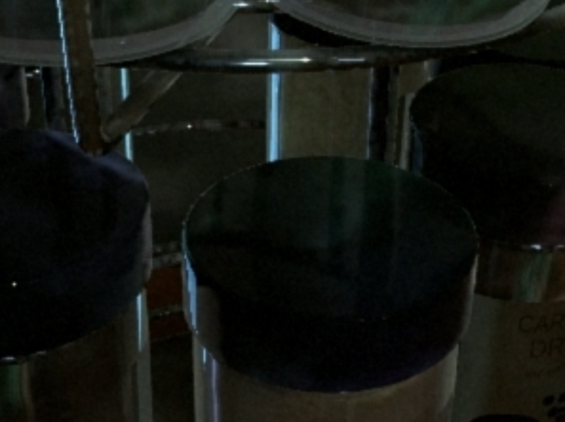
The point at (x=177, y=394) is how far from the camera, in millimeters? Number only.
294

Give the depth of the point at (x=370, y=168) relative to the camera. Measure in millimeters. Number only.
184

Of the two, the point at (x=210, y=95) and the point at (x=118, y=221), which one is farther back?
point at (x=210, y=95)

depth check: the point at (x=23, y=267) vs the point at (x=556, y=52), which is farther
point at (x=556, y=52)

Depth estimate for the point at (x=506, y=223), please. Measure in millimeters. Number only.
187

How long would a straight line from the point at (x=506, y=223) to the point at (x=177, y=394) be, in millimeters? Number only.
132

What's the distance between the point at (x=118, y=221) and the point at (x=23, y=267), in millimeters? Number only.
16

